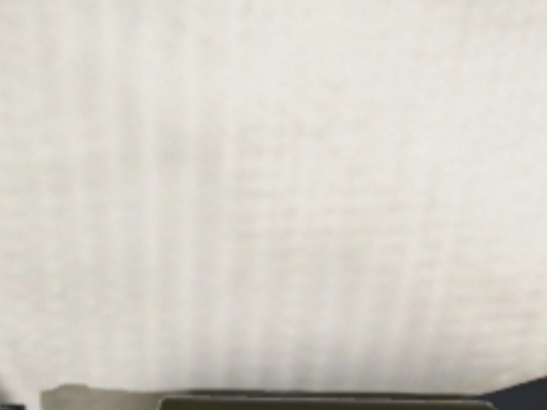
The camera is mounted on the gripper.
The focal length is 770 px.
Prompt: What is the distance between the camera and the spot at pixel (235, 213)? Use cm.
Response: around 9.1 centimeters

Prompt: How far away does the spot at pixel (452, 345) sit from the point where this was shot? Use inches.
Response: around 4.0 inches

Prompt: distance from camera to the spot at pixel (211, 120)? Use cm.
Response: around 8.5 centimeters

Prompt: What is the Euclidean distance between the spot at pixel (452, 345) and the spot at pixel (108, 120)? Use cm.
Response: around 5.2 centimeters

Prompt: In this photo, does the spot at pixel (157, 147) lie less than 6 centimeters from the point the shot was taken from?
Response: no

